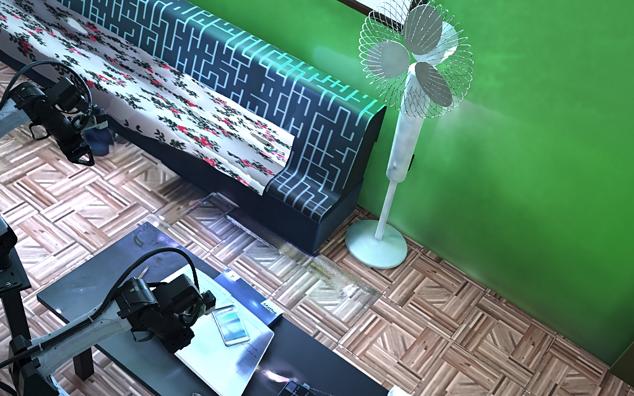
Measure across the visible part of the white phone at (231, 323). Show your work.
Actual size ≈ 7.3 cm
Edges: (218, 329), (242, 319)
Apparent size = √((242 − 218)² + (329 − 319)²) = 26 px
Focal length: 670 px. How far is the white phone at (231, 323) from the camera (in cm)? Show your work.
Depth = focal length × actual size / apparent size = 670 × 7.3 / 26 = 188.1 cm
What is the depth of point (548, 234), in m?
2.438
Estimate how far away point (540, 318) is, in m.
2.665
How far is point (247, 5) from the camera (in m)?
2.771
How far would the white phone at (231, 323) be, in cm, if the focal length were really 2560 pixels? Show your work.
Depth = focal length × actual size / apparent size = 2560 × 7.3 / 26 = 718.8 cm
